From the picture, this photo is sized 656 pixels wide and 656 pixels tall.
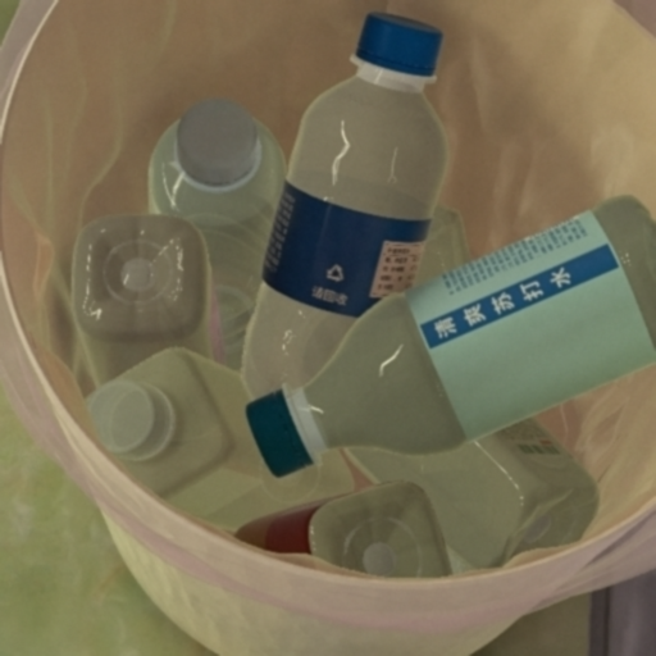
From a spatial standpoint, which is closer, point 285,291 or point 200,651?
point 285,291

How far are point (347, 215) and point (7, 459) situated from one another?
9.41 inches

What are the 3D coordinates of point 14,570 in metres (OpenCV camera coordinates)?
(-0.137, 0.106, 0.918)

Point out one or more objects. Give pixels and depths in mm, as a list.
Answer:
- clear plastic bottle (592, 323): 744 mm

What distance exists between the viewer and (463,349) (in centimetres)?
74.4

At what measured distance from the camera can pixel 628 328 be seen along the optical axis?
747mm

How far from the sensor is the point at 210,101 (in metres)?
0.786

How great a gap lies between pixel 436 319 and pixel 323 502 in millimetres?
90

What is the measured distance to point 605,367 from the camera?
0.754 m

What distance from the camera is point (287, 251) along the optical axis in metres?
0.790

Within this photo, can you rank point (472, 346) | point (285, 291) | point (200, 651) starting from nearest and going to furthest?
point (472, 346) < point (285, 291) < point (200, 651)

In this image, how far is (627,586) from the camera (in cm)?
94.4

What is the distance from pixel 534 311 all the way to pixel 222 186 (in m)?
0.131

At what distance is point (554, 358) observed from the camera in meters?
0.749

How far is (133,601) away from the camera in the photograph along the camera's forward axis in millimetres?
917

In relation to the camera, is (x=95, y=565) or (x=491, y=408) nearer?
(x=491, y=408)

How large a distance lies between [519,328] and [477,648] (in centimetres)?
21.0

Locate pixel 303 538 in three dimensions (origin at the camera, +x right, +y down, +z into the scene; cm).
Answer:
(-0.9, 7.9, 78.7)
